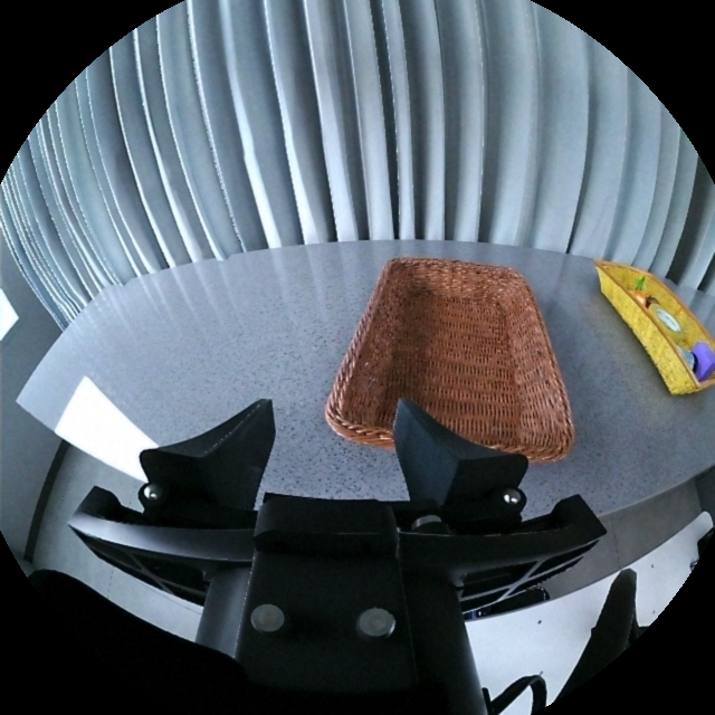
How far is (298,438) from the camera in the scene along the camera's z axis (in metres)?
0.300

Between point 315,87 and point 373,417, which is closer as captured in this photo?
point 373,417

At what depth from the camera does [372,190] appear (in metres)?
0.570

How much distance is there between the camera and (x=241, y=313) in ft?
1.616

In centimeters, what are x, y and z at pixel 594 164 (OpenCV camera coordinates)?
(61.6, -50.0, 38.7)

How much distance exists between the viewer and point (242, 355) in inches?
16.03

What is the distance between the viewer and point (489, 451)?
0.213 feet

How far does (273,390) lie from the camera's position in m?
0.353

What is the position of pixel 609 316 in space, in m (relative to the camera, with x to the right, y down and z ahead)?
(0.522, -0.084, 0.392)

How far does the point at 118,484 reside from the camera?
3.396 ft

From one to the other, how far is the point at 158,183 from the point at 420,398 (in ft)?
3.226

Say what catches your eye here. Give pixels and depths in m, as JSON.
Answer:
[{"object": "brown wicker basket", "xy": [442, 312], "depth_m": 0.410}]

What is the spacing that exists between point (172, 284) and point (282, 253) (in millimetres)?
352

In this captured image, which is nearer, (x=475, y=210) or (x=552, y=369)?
(x=552, y=369)

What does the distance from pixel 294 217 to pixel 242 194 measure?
0.543ft

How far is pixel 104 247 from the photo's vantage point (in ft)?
2.142

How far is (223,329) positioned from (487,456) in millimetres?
498

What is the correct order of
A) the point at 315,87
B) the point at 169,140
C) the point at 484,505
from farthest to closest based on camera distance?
the point at 169,140 → the point at 315,87 → the point at 484,505
